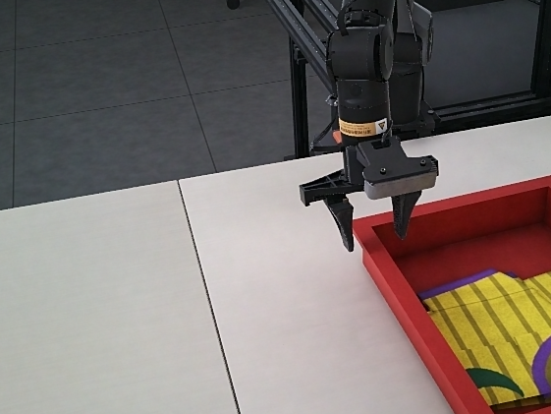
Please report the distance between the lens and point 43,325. Roughly 108.1 centimeters from the viewpoint.
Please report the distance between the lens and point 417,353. Roughly 100.1 centimeters from the viewpoint.
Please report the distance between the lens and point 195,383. Roughly 98.7 centimeters from the viewpoint.
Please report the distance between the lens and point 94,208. Roughly 127.5 centimeters from the viewpoint.
